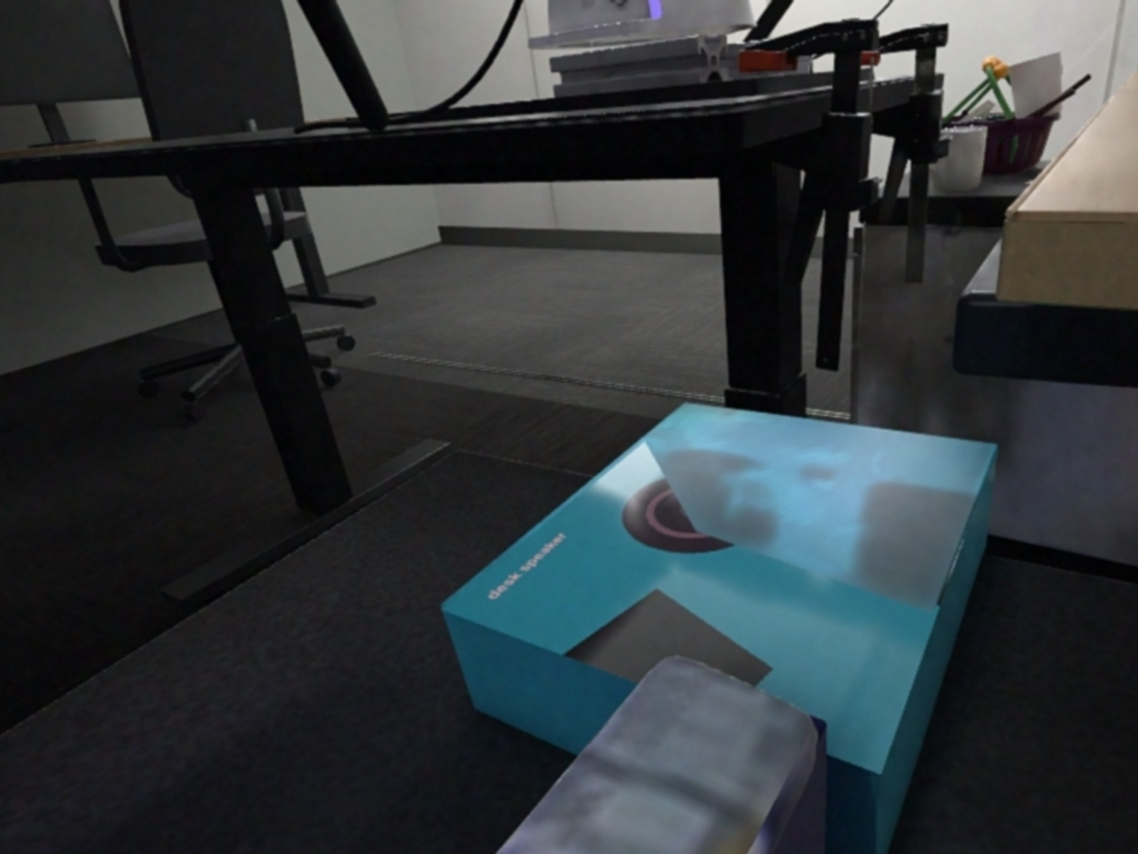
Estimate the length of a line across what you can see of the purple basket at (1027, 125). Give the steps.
Actual size ≈ 15.5 cm
Edges: (967, 95), (1039, 160)
Size in the image = sqrt((1039 - 967)^2 + (160 - 95)^2) = 97 px
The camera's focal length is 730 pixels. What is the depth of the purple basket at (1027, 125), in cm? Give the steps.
Depth = focal length * actual size / size in the image = 730 * 15.5 / 97 = 116.6 cm
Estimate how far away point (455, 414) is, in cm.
193.0
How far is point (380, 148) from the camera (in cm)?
55.3
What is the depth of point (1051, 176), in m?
0.270
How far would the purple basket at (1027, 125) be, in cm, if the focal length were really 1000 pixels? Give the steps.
Depth = focal length * actual size / size in the image = 1000 * 15.5 / 97 = 159.8 cm
